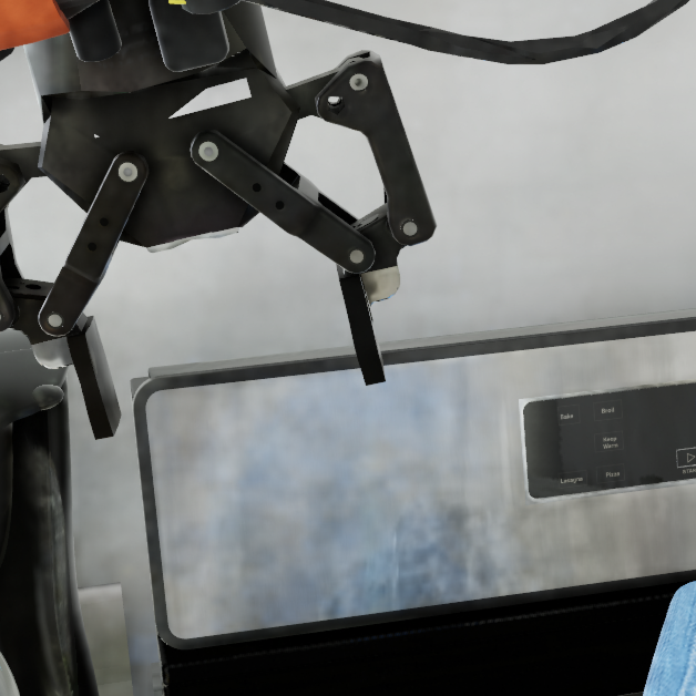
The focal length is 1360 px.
The spot at <152, 135> vs the spot at <595, 130>: is the first one nearer the camera? True or false?

True.

how far away is the spot at <472, 492> from the camera in this shot
Tell me briefly.

Close to 886 mm.

Estimate the camera's range to the spot at <160, 75>. Answer in a sentence.

I'd estimate 394 mm.

